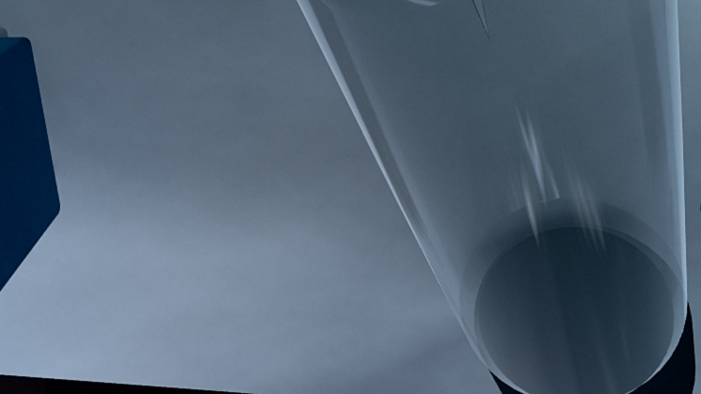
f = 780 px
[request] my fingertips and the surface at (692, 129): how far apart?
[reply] 17.4 centimetres
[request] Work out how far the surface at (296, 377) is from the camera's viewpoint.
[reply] 30.6 centimetres
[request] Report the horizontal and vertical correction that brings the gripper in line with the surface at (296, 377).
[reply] 3.1 centimetres left, 18.2 centimetres down
